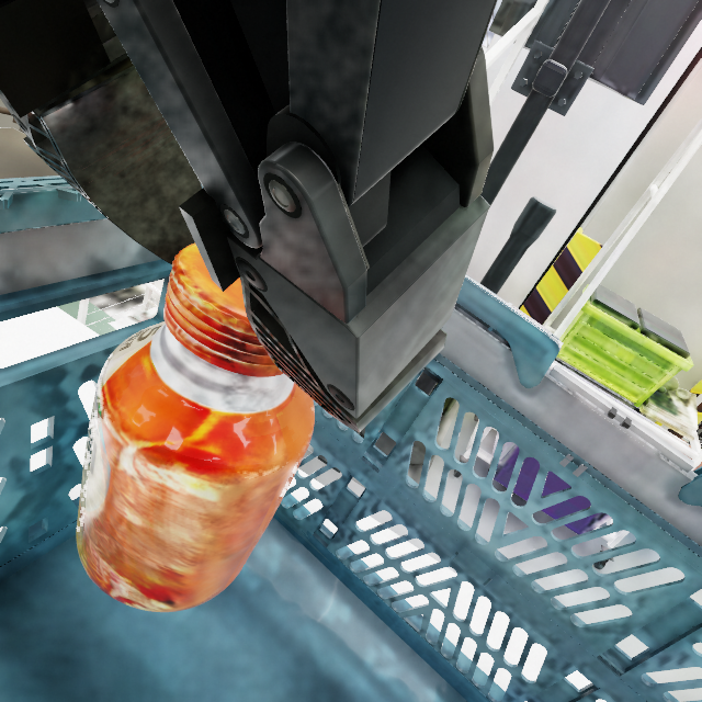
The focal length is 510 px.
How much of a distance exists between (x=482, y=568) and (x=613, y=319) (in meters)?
1.356

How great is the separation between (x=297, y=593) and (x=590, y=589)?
1.511m

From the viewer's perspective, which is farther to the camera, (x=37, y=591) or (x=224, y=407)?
(x=37, y=591)

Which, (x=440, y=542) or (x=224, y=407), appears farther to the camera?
(x=440, y=542)

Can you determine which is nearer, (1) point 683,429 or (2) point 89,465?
(2) point 89,465

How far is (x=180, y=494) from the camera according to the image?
136 millimetres

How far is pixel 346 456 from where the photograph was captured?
1.100 feet

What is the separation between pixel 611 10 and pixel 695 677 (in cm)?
169.4

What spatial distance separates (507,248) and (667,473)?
1.199 meters

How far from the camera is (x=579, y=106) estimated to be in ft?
5.344

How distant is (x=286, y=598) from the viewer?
0.356 meters

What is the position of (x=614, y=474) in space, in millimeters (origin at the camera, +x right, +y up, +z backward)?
(130, -61, -251)

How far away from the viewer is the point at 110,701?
276mm

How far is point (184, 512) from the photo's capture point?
14.1 cm

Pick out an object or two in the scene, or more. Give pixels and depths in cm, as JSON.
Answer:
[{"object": "bottle", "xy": [151, 466], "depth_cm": 13.2}, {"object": "dark grey post", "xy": [530, 231], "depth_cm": 131.0}]

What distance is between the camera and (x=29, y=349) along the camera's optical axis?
17.14 inches

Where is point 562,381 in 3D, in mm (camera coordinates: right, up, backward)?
(104, -15, -252)

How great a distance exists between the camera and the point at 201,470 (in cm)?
13.2
